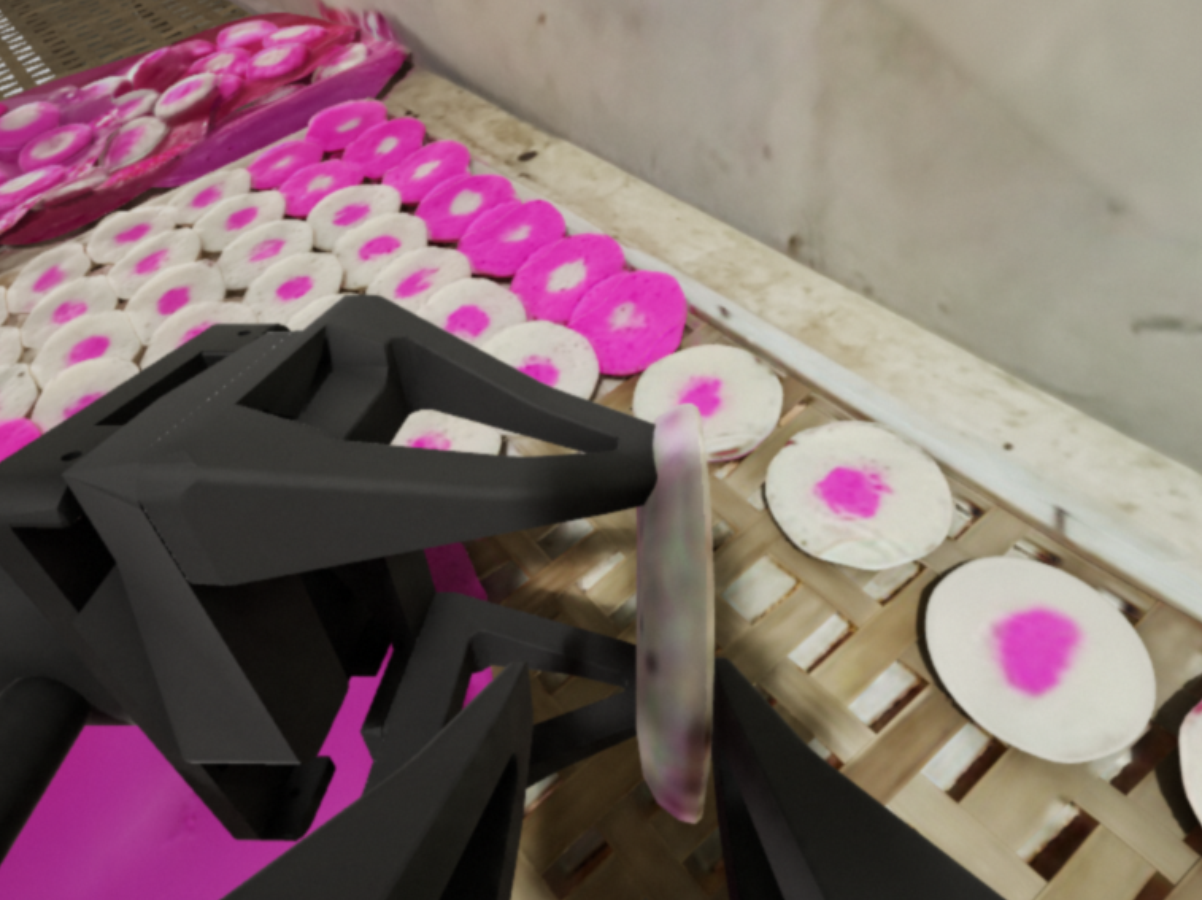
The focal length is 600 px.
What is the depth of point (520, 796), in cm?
9.7
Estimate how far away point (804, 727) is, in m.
0.246
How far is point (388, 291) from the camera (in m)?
0.430
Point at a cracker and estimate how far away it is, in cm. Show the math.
Location: (451, 207)
Edge pixels: (427, 228), (511, 183)
Apparent span = sqrt((511 - 427)**2 + (228 - 183)**2) = 95 px
True span ~ 7.6 cm
Distance = focal length * true span / apparent span = 600 * 7.6 / 95 = 48.0 cm
